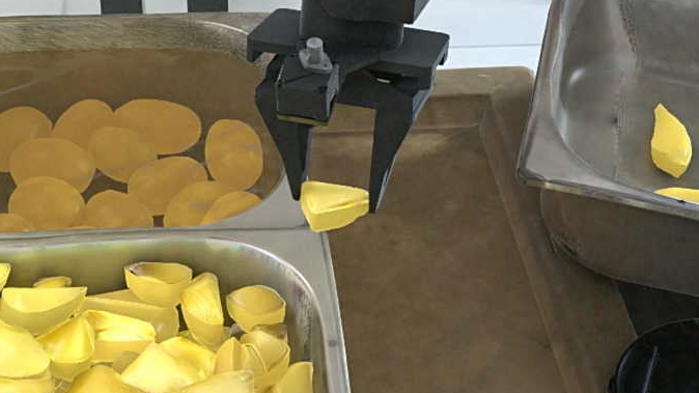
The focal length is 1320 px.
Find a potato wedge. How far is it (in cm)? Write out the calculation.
Pixel: (332, 212)
Opposite edges: (334, 184), (334, 227)
Span in pixels = 227 - 184 = 43 px
Actual span ~ 2.5 cm
Depth = focal length * actual span / span in pixels = 1320 * 2.5 / 43 = 76.7 cm
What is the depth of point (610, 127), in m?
1.042
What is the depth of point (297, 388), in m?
0.726
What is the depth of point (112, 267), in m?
0.785
